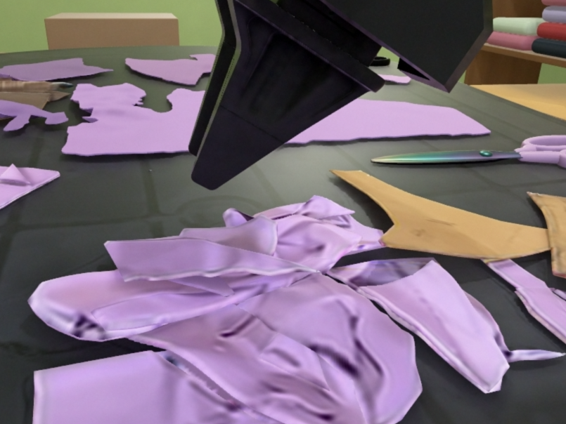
What's the camera's distance to pixel column 309, row 253? Answer in cm. Roughly is fine.
Answer:
28 centimeters.
how far away is the large purple sheet @ column 152, row 128 from the camera in this shot
Answer in cm. Roughly is fine.
Answer:
49 centimeters.
Judge whether the crumpled purple offcut @ column 332, row 356 lies more than 10 centimeters away from the camera. Return a boolean.
Answer:
True
Depth estimate for pixel column 107, row 328, please. Answer in cm. Roughly is fine.
Answer:
21 centimeters.
